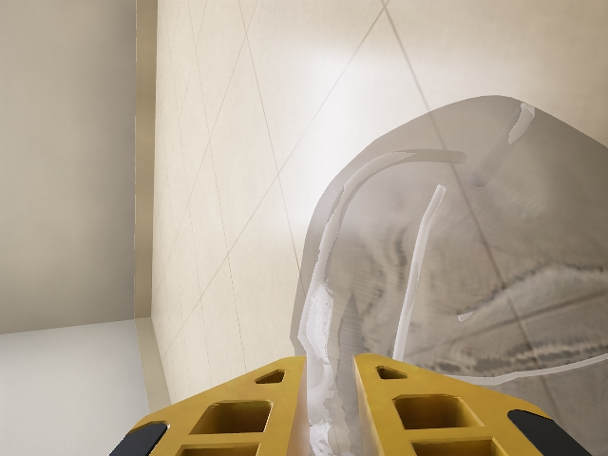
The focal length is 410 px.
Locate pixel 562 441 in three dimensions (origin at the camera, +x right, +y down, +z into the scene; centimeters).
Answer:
(3.4, 2.8, 5.4)

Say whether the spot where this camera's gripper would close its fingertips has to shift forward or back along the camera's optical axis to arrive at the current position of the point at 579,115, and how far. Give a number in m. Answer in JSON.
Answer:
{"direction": "forward", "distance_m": 0.133}

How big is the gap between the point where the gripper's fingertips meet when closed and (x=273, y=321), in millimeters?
552

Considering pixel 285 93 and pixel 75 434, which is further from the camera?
pixel 75 434

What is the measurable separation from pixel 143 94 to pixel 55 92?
326 mm

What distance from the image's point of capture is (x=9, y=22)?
1.49 m

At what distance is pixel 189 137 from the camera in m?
1.16

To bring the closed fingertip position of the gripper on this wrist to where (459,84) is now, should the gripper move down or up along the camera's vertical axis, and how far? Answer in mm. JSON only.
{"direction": "up", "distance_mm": 138}

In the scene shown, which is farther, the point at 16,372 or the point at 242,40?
the point at 16,372

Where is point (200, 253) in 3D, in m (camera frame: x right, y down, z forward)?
(-0.267, 0.065, 1.061)

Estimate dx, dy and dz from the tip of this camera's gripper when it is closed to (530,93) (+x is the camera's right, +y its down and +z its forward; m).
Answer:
(0.133, -0.115, 0.158)

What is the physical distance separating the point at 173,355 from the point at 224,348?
0.72 m

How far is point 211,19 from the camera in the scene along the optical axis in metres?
0.92

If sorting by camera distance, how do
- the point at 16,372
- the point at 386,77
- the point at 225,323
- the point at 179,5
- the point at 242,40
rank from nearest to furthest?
the point at 386,77, the point at 242,40, the point at 225,323, the point at 179,5, the point at 16,372

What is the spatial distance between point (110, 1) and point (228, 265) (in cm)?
135.9

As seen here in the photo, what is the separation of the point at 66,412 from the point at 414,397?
176.3 cm

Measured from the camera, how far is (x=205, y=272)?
101.9cm

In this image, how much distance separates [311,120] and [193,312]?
2.691 feet

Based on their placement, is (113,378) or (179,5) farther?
(113,378)

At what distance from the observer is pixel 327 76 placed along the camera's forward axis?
469 millimetres

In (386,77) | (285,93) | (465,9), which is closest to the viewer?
(465,9)

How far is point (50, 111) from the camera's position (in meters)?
1.63

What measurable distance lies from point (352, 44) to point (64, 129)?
1.63 meters

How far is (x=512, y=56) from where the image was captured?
26.2 centimetres

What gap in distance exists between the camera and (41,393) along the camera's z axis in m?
1.53

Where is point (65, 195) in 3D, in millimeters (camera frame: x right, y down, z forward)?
(-1020, -140, 1752)

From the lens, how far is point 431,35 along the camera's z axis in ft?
1.06
